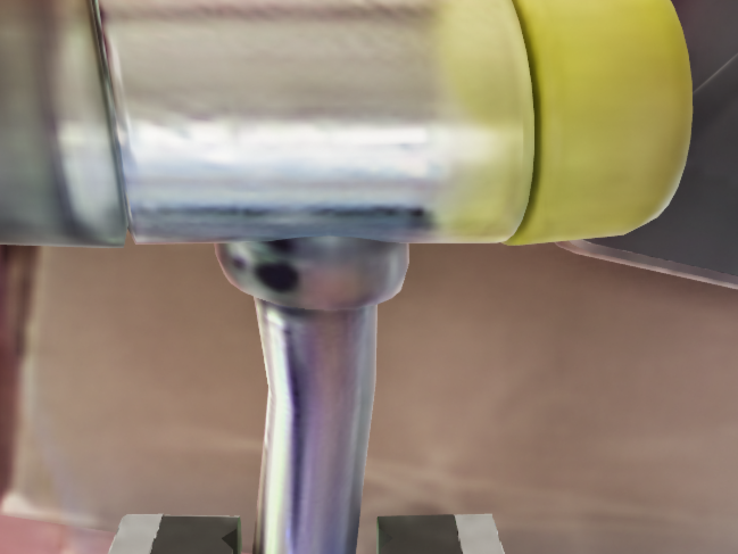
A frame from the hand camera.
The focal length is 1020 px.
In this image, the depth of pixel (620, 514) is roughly 0.19 m.
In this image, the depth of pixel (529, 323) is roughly 0.18 m.
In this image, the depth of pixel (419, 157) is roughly 0.09 m.
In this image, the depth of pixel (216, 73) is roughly 0.09 m.
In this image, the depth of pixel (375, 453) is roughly 0.19 m.
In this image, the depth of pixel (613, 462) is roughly 0.19 m.
